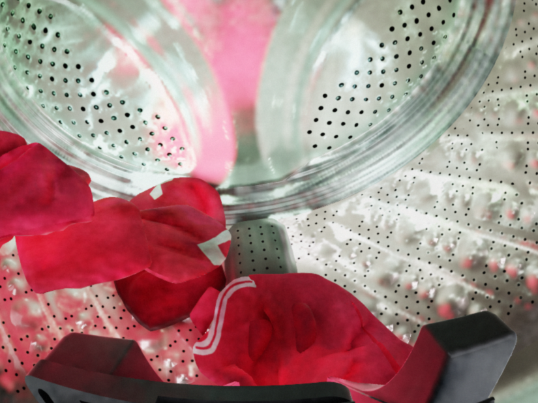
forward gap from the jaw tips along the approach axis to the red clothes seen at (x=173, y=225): 8.1 centimetres
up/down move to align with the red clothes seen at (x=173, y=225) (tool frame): up 6.9 centimetres
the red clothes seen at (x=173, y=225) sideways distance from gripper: left 7.7 centimetres
